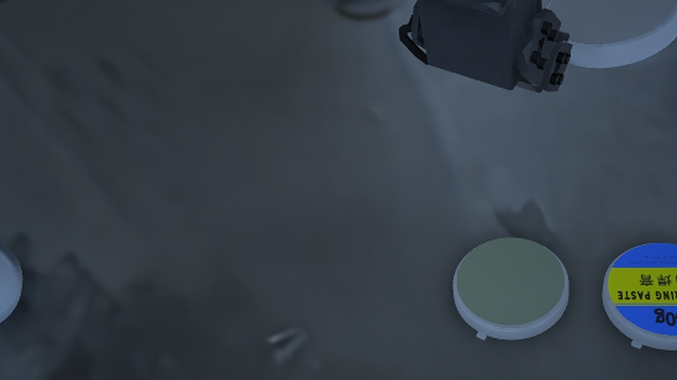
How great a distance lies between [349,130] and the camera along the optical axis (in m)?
0.457

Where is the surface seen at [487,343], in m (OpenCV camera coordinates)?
(0.065, 0.067, 0.348)

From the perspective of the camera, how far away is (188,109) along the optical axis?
49.7 centimetres

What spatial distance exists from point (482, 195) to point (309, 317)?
10.8cm

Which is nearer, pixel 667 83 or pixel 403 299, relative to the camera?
pixel 403 299

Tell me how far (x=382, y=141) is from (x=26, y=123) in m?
0.232

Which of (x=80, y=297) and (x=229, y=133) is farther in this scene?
(x=229, y=133)

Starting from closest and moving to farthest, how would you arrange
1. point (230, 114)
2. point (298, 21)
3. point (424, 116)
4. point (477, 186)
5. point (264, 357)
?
point (264, 357), point (477, 186), point (424, 116), point (230, 114), point (298, 21)

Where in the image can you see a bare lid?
(622, 22)

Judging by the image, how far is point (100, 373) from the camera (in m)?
0.378

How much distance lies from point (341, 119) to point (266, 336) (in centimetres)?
14.6

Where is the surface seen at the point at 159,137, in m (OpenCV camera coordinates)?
(-0.106, -0.031, 0.484)

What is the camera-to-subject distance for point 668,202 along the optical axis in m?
0.379

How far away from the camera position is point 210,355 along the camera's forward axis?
1.223ft

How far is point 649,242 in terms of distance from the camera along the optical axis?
36.6 centimetres

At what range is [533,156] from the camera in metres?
0.416

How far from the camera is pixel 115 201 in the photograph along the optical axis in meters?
0.454

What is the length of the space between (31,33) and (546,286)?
1.378 feet
